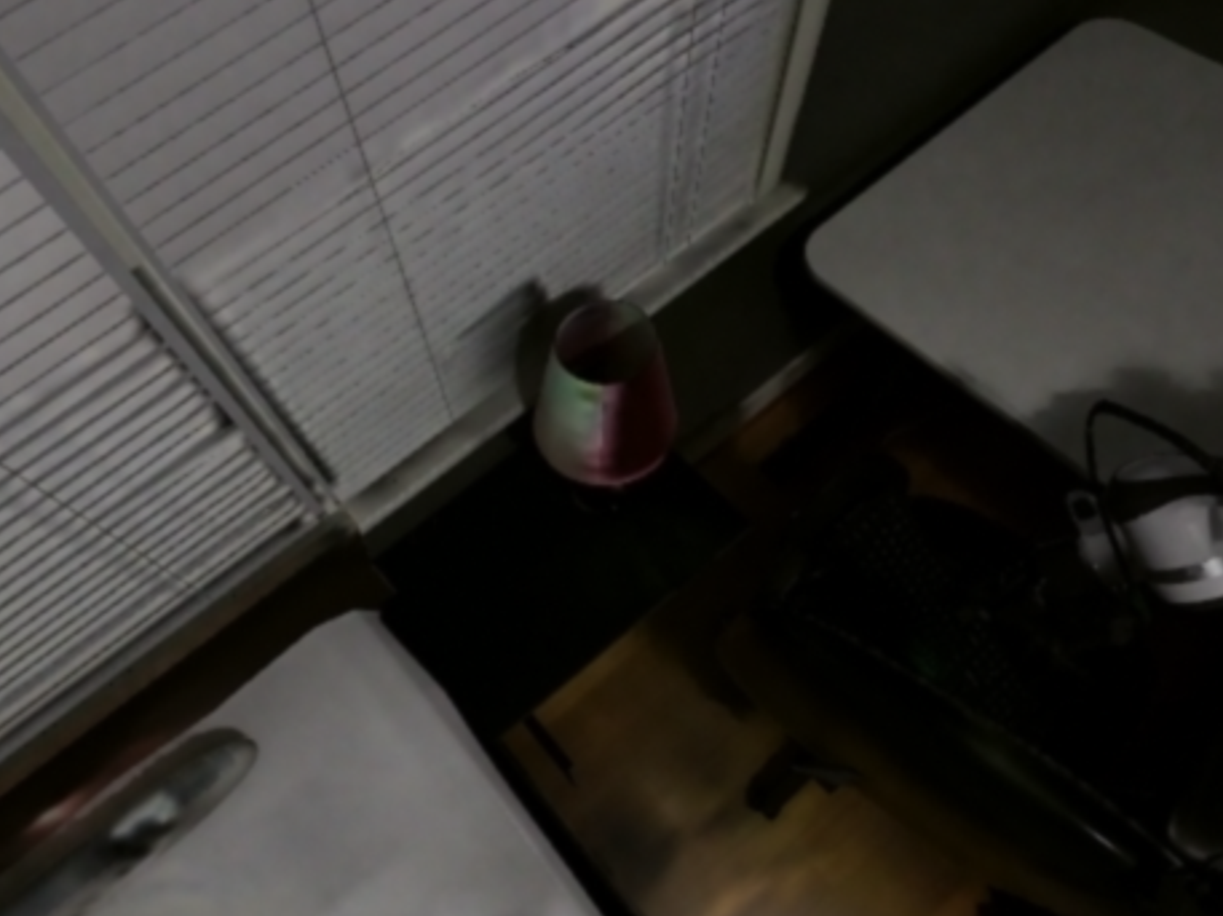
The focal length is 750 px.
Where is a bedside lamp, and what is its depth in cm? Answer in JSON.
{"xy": [576, 443], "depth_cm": 92.9}
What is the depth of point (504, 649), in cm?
112.1
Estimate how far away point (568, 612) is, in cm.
113.0
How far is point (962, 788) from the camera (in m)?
0.683
